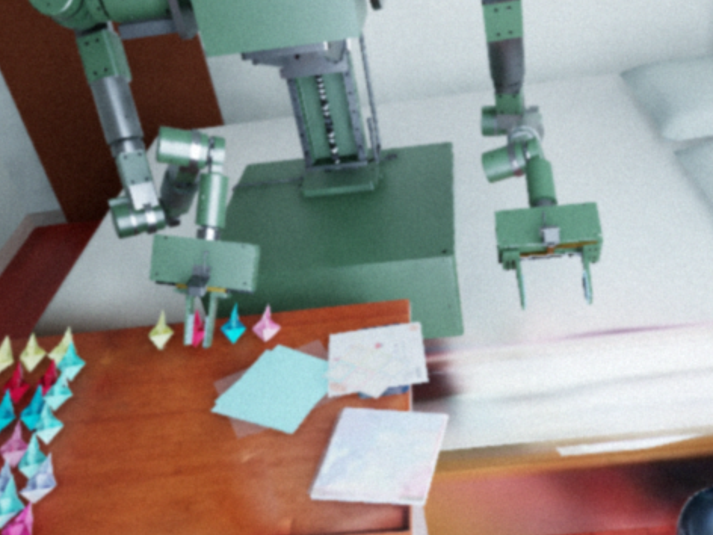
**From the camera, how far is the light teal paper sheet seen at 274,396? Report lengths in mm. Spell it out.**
one thousand one hundred forty-nine millimetres

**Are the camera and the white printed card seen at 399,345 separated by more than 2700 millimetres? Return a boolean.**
false

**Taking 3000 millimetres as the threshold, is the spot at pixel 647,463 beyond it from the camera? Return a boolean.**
false

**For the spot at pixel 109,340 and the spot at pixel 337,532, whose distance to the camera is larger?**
the spot at pixel 109,340

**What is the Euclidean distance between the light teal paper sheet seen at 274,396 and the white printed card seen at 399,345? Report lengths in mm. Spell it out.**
two hundred eight millimetres

